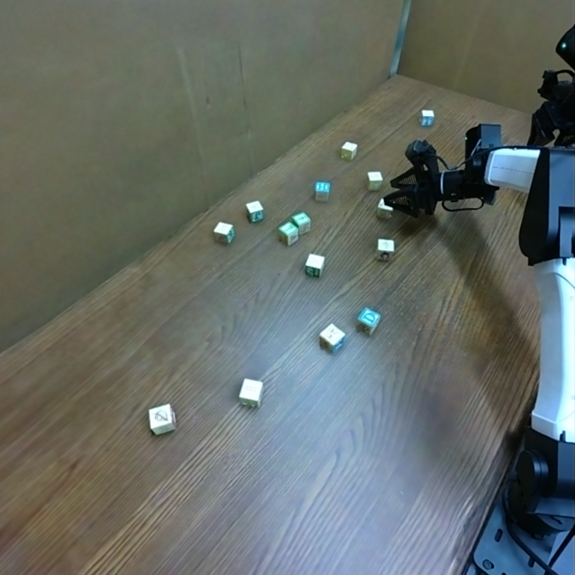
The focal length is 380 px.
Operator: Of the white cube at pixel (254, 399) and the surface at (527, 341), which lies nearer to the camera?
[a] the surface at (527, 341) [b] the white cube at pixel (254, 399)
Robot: [b]
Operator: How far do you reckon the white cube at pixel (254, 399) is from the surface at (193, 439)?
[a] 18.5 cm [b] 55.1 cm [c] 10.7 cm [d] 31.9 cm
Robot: [c]
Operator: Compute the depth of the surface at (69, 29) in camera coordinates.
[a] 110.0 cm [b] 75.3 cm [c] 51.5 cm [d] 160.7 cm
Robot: [c]
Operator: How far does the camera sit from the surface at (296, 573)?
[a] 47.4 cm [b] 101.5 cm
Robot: [a]
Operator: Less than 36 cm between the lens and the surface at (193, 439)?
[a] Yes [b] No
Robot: [b]
